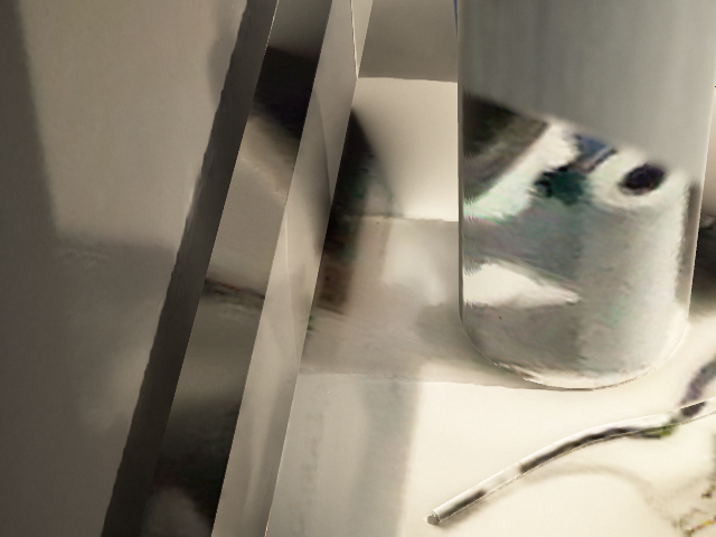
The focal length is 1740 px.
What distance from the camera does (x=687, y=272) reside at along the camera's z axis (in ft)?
1.451

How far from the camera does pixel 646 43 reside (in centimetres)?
37.8

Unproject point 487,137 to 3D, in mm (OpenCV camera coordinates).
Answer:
(30, -31, 409)

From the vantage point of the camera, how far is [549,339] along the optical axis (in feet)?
1.440

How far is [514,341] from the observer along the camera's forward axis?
446mm

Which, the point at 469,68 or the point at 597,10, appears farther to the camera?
the point at 469,68

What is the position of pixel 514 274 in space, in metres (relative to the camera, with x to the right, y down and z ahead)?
(0.039, 0.002, 0.430)

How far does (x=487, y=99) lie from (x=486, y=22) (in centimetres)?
2.1

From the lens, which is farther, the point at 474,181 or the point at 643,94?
the point at 474,181

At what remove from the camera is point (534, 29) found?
37.9 cm

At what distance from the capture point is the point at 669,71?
15.20 inches

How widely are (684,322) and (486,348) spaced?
53 millimetres

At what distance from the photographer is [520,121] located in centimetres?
39.8

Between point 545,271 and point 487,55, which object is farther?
point 545,271

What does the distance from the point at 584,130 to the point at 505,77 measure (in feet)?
0.071

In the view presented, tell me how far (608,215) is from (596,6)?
5.9 cm

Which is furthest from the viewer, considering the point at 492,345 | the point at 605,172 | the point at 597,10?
the point at 492,345

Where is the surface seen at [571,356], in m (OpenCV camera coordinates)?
(0.054, 0.022, 0.441)

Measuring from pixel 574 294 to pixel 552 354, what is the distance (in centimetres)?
2.2

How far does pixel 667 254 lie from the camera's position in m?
0.427

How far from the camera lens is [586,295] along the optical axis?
0.427 m

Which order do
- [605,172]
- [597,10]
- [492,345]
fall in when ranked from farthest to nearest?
[492,345] > [605,172] > [597,10]
